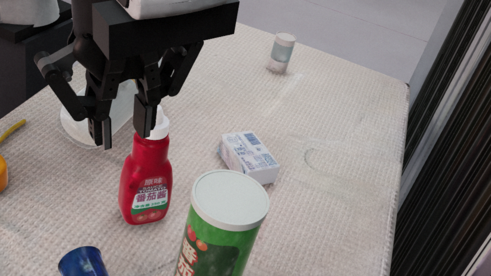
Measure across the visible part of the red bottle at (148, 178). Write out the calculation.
Physical size: about 6.5 cm
Endpoints: (119, 178), (173, 178)
Size in the image = 173 - 119 = 54 px
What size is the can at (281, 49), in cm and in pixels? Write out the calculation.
Physical size: about 8.5 cm
Endpoints: (275, 73), (287, 32)
Size in the image = sqrt((287 - 275)^2 + (73 - 32)^2) = 43 px
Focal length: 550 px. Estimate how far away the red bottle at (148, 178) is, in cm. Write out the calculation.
Distance = focal length * physical size / size in the image = 550 * 6.5 / 54 = 66.2 cm
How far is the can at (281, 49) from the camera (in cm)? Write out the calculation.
Distance = focal length * physical size / size in the image = 550 * 8.5 / 43 = 108.7 cm
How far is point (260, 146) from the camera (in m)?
0.84
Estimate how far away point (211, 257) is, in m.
0.48
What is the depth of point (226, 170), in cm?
50.3
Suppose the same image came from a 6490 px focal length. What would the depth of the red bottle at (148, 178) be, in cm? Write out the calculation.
Distance = focal length * physical size / size in the image = 6490 * 6.5 / 54 = 781.2 cm
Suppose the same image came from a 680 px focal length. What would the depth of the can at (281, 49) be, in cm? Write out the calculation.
Distance = focal length * physical size / size in the image = 680 * 8.5 / 43 = 134.4 cm
